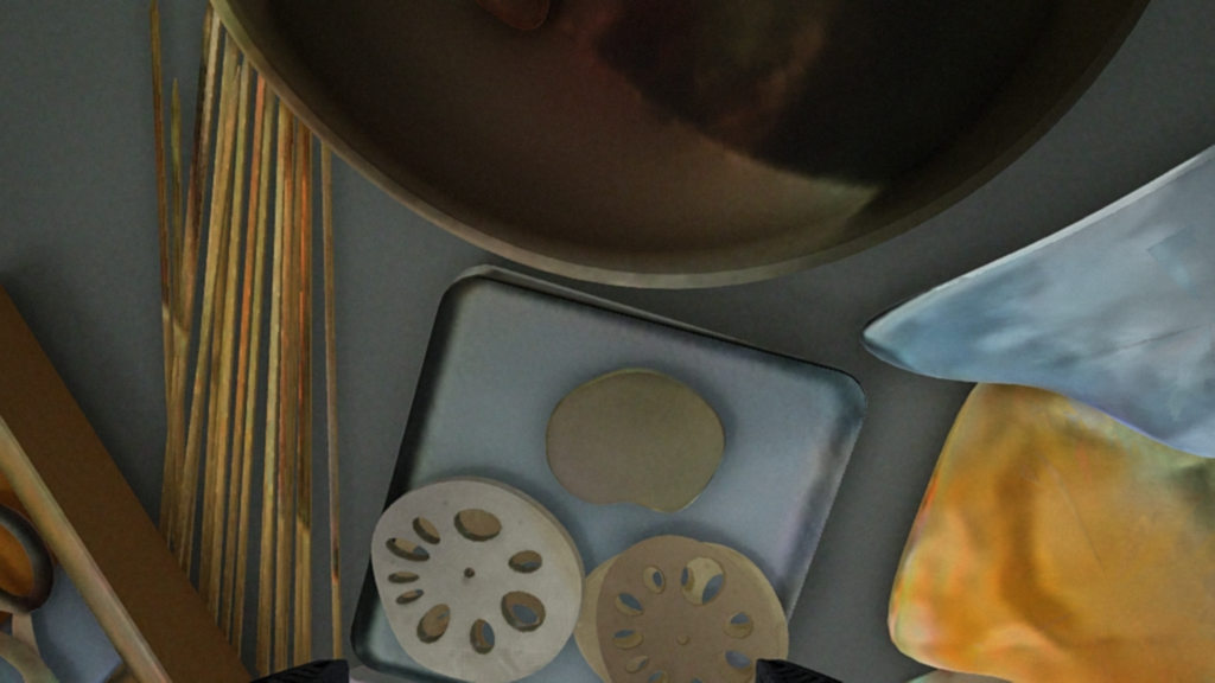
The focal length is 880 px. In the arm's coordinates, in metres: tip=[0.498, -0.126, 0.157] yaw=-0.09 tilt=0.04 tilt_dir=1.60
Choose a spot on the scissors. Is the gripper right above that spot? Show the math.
Scissors: at (25, 653)
Going straight down, the gripper lands at: (574, 506)
Error right in the image ≈ -0.203 m
Error up in the image ≈ -0.055 m
Image right, in the arm's axes = (cos(yaw), sin(yaw)) = (cos(-0.09), sin(-0.09)) = (0.996, -0.090)
Image up, in the arm's axes = (-sin(yaw), cos(yaw)) = (0.090, 0.996)
Move = error right · image right + error up · image up = -0.203 · (0.996, -0.090) + (-0.055) · (0.090, 0.996) = (-0.207, -0.037) m
Target = tip + move = (0.498, -0.126) + (-0.207, -0.037) = (0.291, -0.163) m
Distance to move = √((-0.207)² + (-0.037)²) = 0.210 m
Lined up (within 0.02 m)? 0.210 ≥ 0.02, so no
